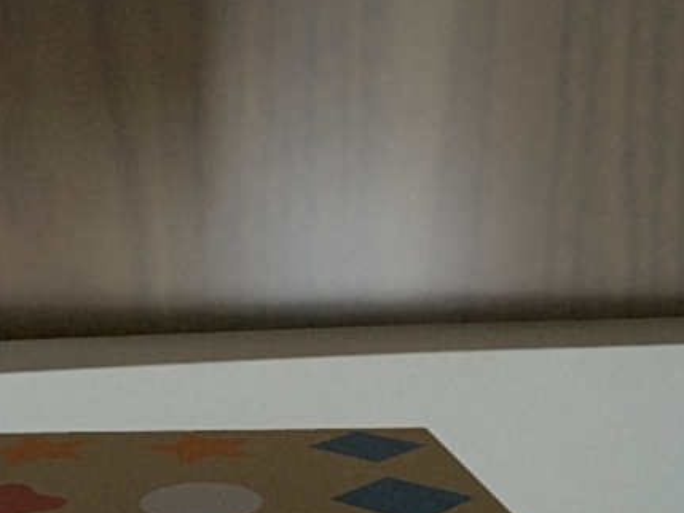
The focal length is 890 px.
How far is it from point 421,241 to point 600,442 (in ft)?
0.200

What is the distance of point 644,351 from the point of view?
204mm

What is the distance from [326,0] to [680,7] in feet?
0.237

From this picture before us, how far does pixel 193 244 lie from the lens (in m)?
0.191

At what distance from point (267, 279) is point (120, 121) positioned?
4.7cm

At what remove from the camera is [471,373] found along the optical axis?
19.9 cm

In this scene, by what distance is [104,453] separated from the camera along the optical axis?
0.310 ft

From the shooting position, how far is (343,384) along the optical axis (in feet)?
0.637

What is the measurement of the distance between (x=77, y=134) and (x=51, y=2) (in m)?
0.027

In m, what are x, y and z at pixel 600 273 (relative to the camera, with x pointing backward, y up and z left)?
(-0.210, -0.003, -0.057)

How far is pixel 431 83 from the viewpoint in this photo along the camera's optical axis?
18.7 centimetres

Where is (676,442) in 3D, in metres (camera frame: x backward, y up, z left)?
(-0.214, -0.041, -0.074)

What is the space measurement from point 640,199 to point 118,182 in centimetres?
11.3

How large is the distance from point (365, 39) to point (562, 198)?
0.185ft

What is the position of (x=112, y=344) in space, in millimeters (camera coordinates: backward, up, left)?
(-190, -19, 50)

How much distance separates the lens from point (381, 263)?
0.657 ft

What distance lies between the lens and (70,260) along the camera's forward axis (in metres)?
0.188

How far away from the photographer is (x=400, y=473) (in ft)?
0.295
